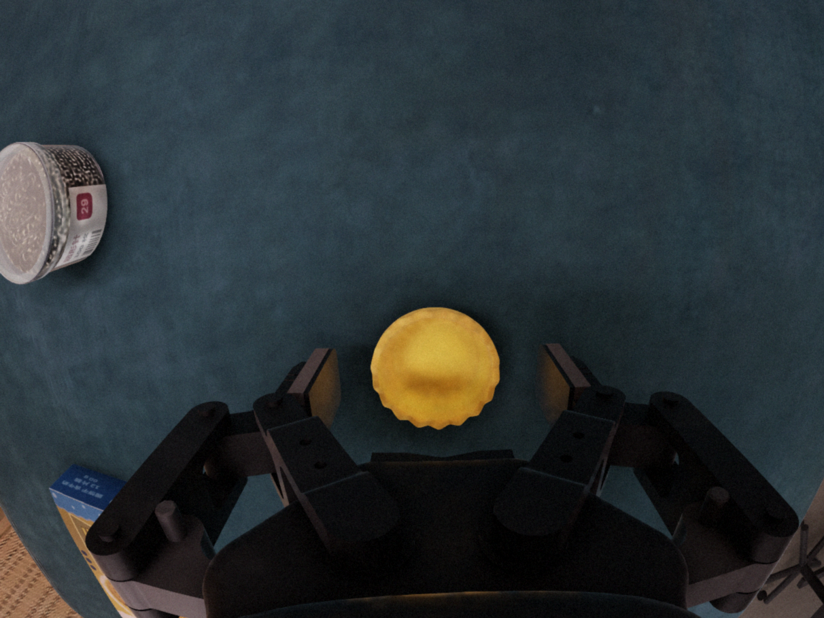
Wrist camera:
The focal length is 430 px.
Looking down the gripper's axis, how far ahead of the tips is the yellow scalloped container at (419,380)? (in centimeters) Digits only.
1.4
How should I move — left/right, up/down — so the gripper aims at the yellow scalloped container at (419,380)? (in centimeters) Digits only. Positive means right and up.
-0.7, -1.2
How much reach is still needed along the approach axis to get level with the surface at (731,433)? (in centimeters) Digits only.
1.8
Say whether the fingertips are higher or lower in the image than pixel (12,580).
higher
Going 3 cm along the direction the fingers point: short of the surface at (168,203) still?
no
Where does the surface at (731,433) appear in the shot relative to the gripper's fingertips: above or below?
below
